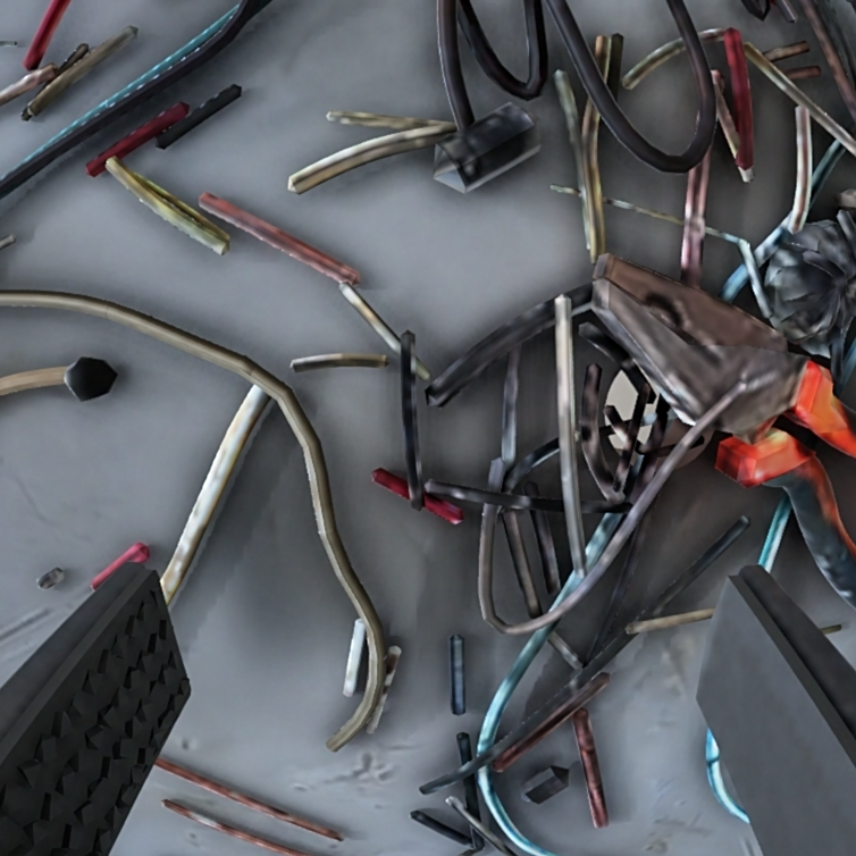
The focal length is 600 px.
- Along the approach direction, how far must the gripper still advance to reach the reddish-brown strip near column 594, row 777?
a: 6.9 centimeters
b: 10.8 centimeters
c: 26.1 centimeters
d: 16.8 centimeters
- a
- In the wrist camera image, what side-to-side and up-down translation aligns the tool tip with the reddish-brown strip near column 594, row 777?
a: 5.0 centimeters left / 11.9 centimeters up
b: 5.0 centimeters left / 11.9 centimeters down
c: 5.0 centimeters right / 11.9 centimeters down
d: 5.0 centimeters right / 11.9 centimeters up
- c
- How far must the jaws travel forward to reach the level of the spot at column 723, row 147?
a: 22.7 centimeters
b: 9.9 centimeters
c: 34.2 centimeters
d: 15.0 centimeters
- b
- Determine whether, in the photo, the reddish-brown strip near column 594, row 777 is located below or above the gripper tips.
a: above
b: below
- b
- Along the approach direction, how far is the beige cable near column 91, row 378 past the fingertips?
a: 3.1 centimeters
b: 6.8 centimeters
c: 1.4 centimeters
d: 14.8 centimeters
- b
